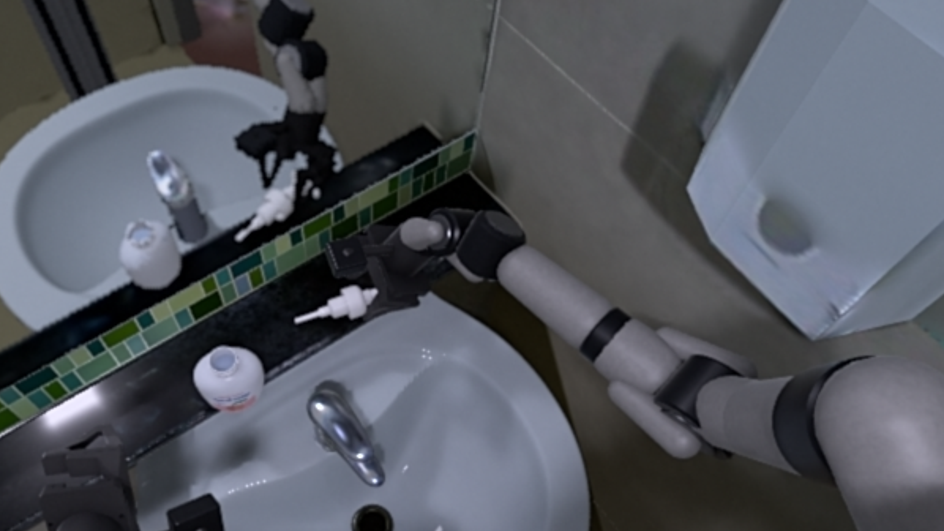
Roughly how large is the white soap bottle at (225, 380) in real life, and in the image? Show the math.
True size ≈ 8.5 cm
Opposite edges: (194, 380), (263, 380)
Apparent size = 263 - 194 = 69 px
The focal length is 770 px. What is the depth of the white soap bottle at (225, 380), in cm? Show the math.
Depth = focal length * true size / apparent size = 770 * 8.5 / 69 = 94.9 cm
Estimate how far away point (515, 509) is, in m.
1.09
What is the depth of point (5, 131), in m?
0.66
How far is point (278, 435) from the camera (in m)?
1.08
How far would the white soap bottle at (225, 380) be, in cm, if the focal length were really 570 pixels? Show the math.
Depth = focal length * true size / apparent size = 570 * 8.5 / 69 = 70.2 cm
